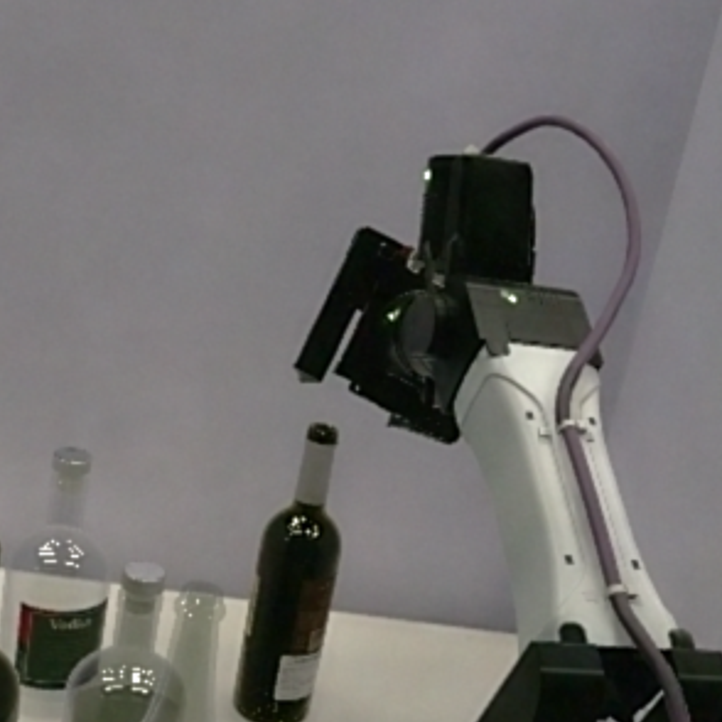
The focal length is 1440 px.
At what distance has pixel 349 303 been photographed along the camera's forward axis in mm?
925

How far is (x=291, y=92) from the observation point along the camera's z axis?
1416mm

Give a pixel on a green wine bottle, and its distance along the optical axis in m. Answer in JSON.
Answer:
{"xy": [268, 701], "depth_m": 1.305}

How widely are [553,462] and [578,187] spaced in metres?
0.841

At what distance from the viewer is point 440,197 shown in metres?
0.820

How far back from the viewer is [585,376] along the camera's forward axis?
2.364ft

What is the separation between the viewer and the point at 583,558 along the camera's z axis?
63.5 centimetres

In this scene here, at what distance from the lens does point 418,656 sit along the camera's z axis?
1.513m

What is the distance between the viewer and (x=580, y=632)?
0.602 m

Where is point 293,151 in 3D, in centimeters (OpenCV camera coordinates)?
(-6.6, -20.3, 143.3)

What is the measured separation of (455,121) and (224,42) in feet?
0.771

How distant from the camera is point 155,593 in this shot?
104.6 centimetres

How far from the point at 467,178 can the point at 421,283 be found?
132mm

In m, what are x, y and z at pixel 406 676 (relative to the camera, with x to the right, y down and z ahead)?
(0.047, 0.326, 1.467)
